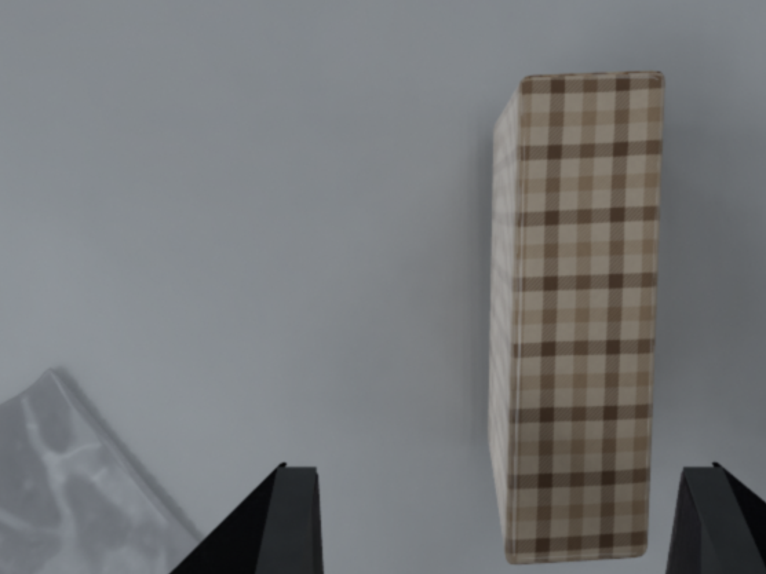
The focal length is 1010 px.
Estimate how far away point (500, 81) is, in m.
0.312
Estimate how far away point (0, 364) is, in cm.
32.1
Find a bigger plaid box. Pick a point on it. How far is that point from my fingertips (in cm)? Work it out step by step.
Where the fingertips would meet: at (495, 517), depth ~ 16.5 cm
Bigger plaid box: at (549, 380), depth ~ 21.2 cm
Forward = object depth - fingertip depth = 21.2 - 16.5 = 4.7 cm
Right of the fingertips ~ 1.5 cm
Down from the fingertips ~ -1.9 cm
Distance = sqrt(forward**2 + right**2 + down**2) = sqrt(4.7**2 + 1.5**2 + (-1.9)**2) = 5.3 cm
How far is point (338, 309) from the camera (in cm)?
31.7
